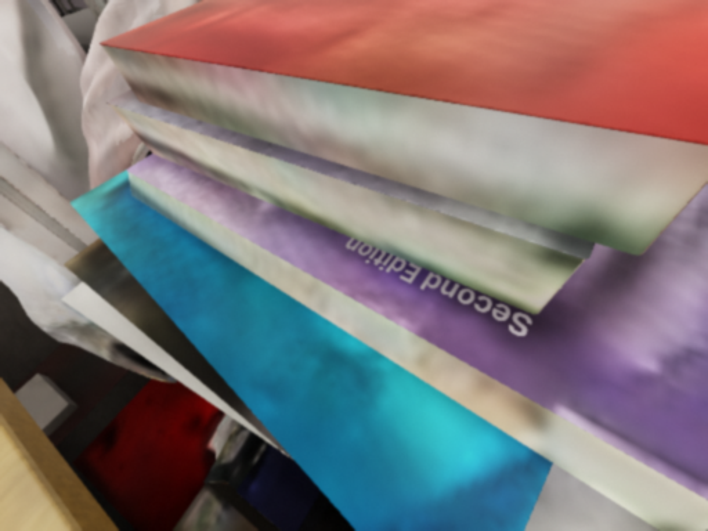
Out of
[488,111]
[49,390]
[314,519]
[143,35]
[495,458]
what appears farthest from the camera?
[49,390]

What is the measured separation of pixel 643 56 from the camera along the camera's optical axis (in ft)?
0.210

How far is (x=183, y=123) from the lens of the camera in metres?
0.134

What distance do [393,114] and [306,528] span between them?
0.794 meters

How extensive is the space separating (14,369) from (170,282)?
1.458 metres

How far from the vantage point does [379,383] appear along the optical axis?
10.2cm

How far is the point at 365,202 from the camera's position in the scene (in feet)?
0.321

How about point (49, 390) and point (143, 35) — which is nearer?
point (143, 35)

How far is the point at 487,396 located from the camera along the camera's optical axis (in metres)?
0.089

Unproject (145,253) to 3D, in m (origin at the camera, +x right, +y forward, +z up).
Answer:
(-0.106, 0.156, 0.006)

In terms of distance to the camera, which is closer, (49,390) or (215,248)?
(215,248)

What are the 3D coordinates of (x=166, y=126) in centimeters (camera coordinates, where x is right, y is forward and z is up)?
(-8.7, 14.2, 6.5)

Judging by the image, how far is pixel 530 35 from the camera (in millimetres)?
78

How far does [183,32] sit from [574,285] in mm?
179

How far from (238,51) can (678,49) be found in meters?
0.116

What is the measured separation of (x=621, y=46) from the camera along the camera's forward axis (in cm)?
6.8

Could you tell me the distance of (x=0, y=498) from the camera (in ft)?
0.396

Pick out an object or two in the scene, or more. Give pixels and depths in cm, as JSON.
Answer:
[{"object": "blue book", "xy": [410, 476], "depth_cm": 8.6}]
